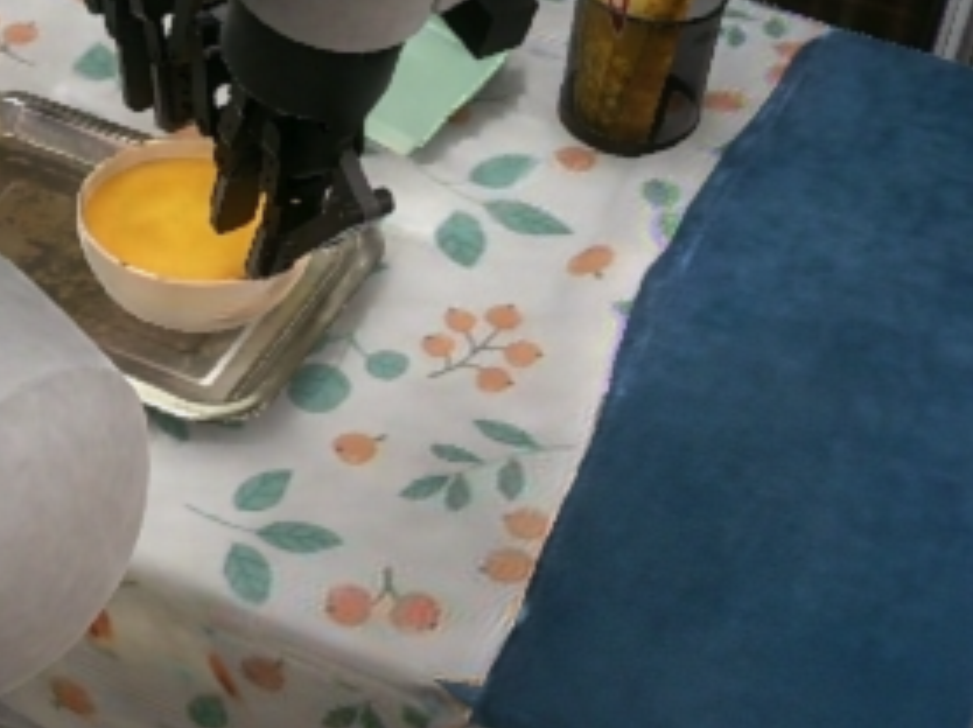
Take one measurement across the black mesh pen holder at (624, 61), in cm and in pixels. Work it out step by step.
Real size ≈ 7.6 cm
Opposite edges: (570, 43), (709, 65)
Size in pixels = √((709 − 570)² + (65 − 43)²) = 141 px
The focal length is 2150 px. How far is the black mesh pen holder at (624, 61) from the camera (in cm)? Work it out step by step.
Distance = focal length × real size ÷ size in pixels = 2150 × 7.6 ÷ 141 = 115.9 cm
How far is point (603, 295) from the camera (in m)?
1.089
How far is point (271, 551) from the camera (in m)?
0.954
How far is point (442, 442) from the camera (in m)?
1.017
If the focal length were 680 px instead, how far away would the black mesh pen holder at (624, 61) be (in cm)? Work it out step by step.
Distance = focal length × real size ÷ size in pixels = 680 × 7.6 ÷ 141 = 36.7 cm
